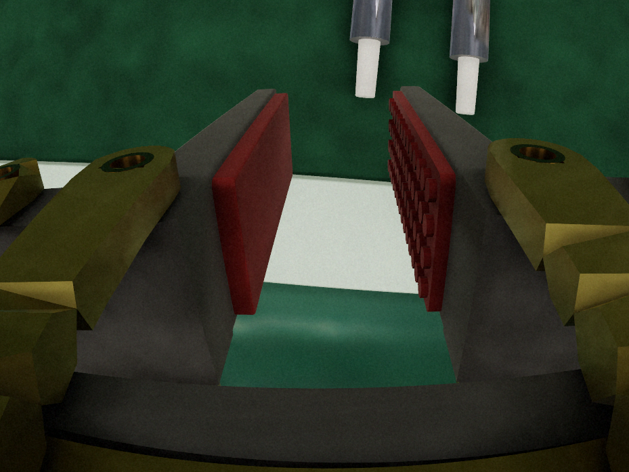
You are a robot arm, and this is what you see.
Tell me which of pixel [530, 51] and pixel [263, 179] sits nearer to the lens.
Pixel [263, 179] is nearer the lens.

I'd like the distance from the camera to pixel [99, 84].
Estimated at 18.2 centimeters.

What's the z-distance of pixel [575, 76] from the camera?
Approximately 16.5 centimeters.

